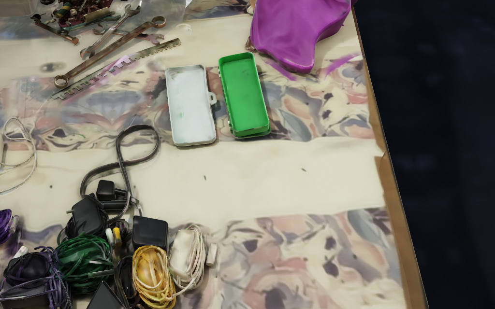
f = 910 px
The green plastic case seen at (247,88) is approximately 0.07 m in width.
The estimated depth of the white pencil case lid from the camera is 1.71 m.
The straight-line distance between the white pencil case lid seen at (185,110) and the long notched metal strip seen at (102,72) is 0.21 m.
